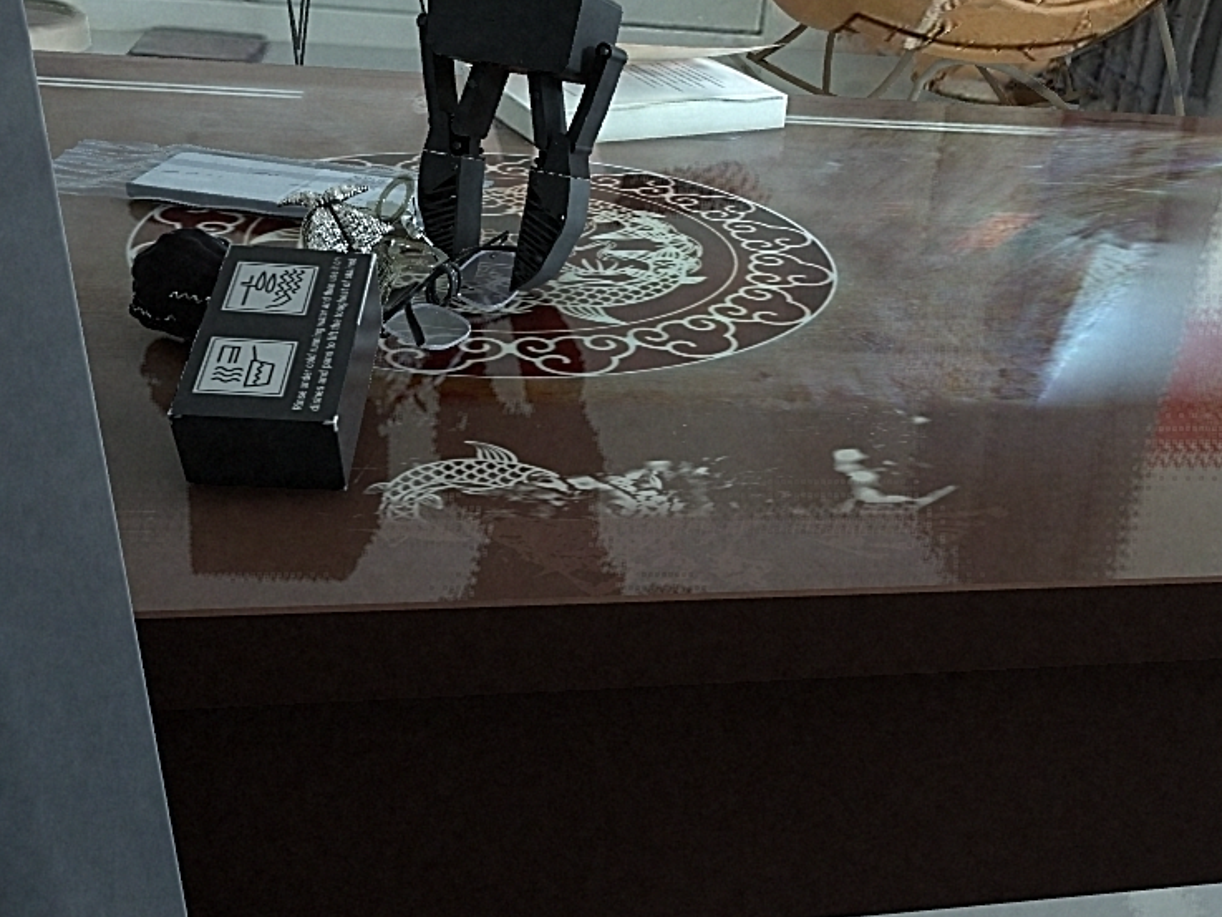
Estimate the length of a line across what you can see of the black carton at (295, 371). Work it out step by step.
Physical size: about 6.7 cm
Opposite edges: (190, 349), (368, 387)
Size in pixels = sqrt((368 - 190)^2 + (387 - 349)^2) = 182 px
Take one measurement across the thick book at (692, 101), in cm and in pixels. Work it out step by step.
Physical size: about 6.2 cm
Opposite edges: (692, 46), (692, 133)
Size in pixels = 133 - 46 = 87 px
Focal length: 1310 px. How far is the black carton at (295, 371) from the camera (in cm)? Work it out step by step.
Depth = focal length * physical size / size in pixels = 1310 * 6.7 / 182 = 48.2 cm
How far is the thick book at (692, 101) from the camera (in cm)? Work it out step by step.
Depth = focal length * physical size / size in pixels = 1310 * 6.2 / 87 = 93.4 cm
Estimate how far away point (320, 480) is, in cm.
49.8
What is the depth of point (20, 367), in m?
0.270
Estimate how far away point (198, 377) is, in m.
0.484
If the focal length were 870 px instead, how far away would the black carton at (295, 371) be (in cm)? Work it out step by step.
Depth = focal length * physical size / size in pixels = 870 * 6.7 / 182 = 32.0 cm
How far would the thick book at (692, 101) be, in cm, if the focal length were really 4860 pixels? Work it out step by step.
Depth = focal length * physical size / size in pixels = 4860 * 6.2 / 87 = 346.3 cm
